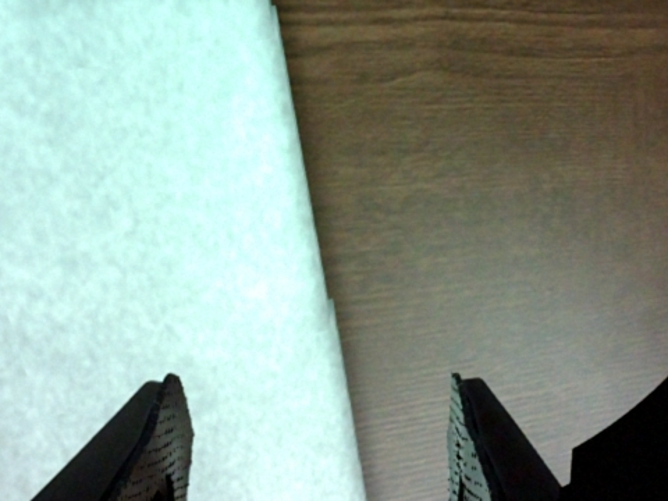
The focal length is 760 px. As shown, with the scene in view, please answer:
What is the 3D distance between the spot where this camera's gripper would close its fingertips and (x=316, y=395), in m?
0.096

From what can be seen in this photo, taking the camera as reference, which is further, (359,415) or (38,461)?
(359,415)

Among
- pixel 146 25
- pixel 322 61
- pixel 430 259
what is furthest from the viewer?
pixel 430 259

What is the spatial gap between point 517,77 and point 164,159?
0.329 ft

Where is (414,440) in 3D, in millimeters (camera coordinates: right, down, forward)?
(24, 57, 228)

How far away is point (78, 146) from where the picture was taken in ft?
0.560

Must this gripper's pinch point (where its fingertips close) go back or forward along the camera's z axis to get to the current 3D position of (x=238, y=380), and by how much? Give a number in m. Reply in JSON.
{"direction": "forward", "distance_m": 0.085}

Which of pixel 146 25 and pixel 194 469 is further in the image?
pixel 194 469

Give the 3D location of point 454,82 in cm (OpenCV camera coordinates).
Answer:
(3.3, -4.5, 20.5)

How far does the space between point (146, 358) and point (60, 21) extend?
0.261 ft

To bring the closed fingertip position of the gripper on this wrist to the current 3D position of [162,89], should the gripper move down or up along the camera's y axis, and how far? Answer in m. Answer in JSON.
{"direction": "up", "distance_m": 0.058}

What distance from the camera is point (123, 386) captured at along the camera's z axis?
18.7cm

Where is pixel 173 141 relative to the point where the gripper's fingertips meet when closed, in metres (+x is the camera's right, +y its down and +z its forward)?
(-0.035, -0.047, 0.065)

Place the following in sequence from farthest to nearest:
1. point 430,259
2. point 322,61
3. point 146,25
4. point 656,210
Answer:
point 656,210
point 430,259
point 322,61
point 146,25

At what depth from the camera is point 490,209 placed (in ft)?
0.718

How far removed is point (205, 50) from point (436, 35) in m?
0.063

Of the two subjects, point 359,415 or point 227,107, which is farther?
point 359,415

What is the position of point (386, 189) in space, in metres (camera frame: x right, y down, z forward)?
(0.014, -0.016, 0.205)

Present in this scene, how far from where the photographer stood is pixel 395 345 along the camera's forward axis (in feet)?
0.716

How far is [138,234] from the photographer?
180mm

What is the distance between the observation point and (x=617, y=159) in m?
0.231

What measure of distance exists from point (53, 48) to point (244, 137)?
0.149 ft

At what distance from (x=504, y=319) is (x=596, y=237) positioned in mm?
40

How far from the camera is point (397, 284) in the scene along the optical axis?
0.701ft

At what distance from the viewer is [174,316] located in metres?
0.188

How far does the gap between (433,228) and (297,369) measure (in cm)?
5.4

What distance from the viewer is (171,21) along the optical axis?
17.1cm
